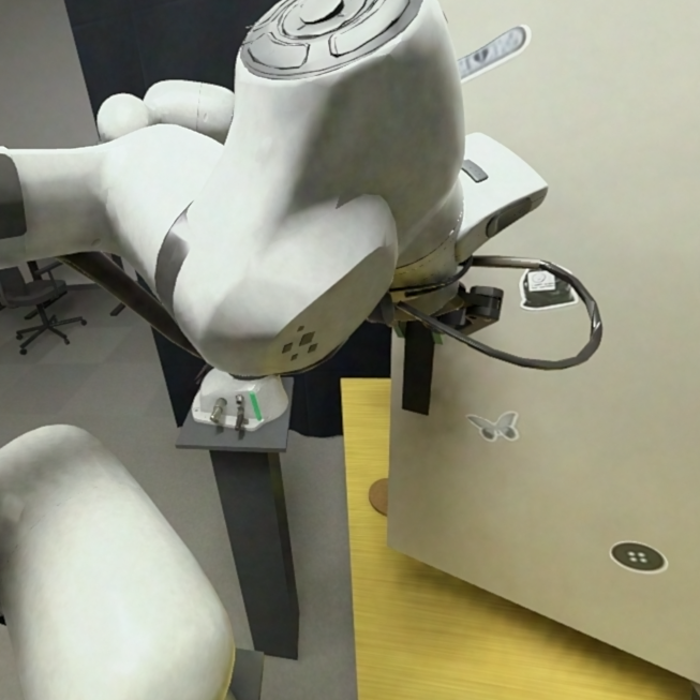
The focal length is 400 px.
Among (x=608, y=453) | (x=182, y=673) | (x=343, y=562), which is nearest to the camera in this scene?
(x=182, y=673)

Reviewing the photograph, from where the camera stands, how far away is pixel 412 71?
140mm

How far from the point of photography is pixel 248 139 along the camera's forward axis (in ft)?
0.47

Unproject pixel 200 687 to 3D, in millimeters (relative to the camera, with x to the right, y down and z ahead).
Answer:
(-82, 162, 195)

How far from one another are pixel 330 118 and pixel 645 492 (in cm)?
52.3

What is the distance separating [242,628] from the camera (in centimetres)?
138.9

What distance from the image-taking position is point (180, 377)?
6.382 ft

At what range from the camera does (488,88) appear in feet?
1.19

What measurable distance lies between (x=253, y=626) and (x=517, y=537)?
102.0cm

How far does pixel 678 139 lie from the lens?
36.2cm

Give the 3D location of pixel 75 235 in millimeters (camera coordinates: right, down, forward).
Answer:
(-162, -67, 180)

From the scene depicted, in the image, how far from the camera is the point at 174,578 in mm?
211

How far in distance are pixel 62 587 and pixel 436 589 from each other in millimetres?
745

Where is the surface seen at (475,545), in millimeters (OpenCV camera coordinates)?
(126, 254, 654)

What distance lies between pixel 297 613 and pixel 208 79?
72.64 inches

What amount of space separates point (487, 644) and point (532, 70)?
79.2 cm

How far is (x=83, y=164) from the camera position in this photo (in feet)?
0.55

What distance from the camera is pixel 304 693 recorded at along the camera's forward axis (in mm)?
1293

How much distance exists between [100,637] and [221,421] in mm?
692

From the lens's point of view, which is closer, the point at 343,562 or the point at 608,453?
the point at 608,453

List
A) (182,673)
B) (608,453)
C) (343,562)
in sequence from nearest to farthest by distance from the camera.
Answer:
(182,673) → (608,453) → (343,562)
